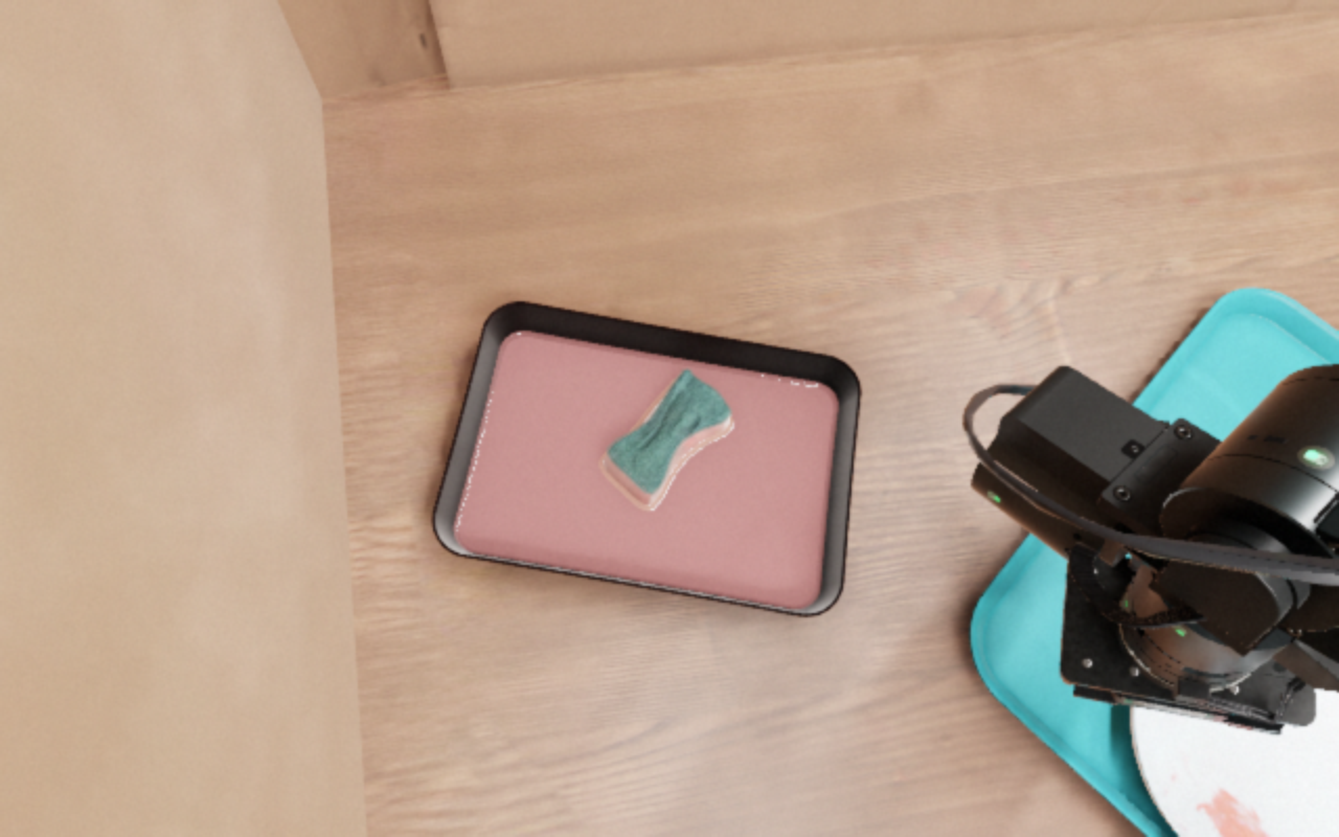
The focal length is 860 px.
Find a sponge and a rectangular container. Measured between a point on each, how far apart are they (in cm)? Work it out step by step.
Sponge: at (632, 463), depth ≈ 57.8 cm
Rectangular container: at (538, 394), depth ≈ 61.4 cm
Difference in the image plane ≈ 8.4 cm
Depth difference = 61.4 - 57.8 = 3.6 cm
Total distance = √(difference in the image plane² + depth difference²) = √(8.4² + 3.6²) = 9.1 cm
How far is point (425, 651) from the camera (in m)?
0.559
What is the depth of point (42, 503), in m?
0.252
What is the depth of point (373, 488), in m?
0.594
